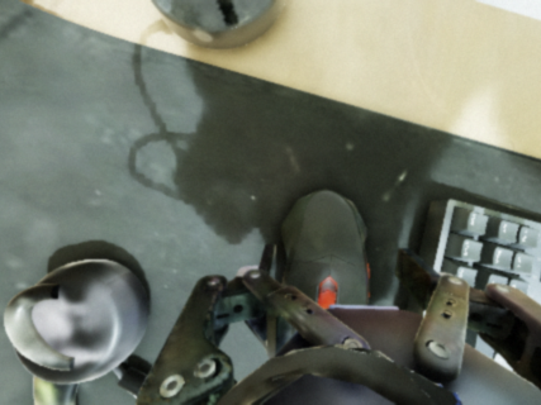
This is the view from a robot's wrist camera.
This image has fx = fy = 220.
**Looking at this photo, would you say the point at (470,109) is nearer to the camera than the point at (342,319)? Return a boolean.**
False

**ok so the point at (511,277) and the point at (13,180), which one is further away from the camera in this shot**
point at (13,180)

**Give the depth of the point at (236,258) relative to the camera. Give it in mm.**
186

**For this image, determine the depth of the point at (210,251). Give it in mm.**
188

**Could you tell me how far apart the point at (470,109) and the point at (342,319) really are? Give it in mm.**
219

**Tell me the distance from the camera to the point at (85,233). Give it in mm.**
198

